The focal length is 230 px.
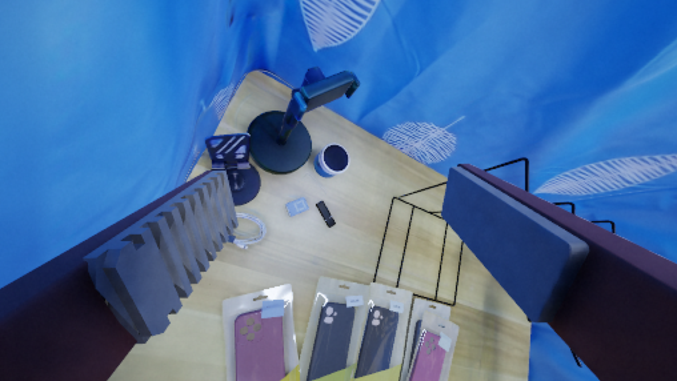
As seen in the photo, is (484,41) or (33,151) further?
(484,41)

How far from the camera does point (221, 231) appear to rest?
0.067 metres

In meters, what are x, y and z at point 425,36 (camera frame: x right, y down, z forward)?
(0.117, -0.207, 0.305)

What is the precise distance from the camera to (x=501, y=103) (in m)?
0.383

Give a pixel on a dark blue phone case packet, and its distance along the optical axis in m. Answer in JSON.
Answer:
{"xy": [343, 315], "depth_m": 0.458}

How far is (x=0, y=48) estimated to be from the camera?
2.35 inches

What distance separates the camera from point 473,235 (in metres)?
0.060

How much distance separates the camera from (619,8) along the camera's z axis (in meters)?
0.219

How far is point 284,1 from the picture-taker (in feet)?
1.111

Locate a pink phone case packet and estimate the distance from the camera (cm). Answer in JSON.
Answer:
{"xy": [432, 347], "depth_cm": 52.0}

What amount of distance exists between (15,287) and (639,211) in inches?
35.67

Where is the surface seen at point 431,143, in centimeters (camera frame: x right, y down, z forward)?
(21.6, -11.1, 53.2)

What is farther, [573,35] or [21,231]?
[573,35]

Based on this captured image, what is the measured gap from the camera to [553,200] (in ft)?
1.910

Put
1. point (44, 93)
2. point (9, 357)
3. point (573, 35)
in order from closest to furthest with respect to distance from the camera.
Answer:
1. point (9, 357)
2. point (44, 93)
3. point (573, 35)

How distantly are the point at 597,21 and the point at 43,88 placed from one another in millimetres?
422

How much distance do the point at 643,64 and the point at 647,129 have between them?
209mm

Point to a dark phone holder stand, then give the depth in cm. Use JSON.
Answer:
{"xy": [269, 137], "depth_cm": 43.9}

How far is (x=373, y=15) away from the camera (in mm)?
305

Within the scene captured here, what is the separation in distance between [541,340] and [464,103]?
76.3 centimetres
